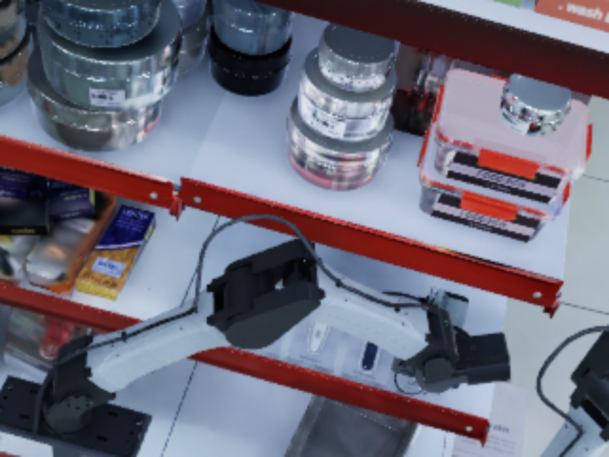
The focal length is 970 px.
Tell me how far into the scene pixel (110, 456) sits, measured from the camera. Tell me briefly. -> 1.30 m from the camera.
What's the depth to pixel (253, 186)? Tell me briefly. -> Roughly 1.23 m from the viewpoint.
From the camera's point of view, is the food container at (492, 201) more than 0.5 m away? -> yes
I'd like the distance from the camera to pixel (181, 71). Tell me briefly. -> The depth is 1.34 m.
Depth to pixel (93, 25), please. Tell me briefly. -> Around 1.09 m.
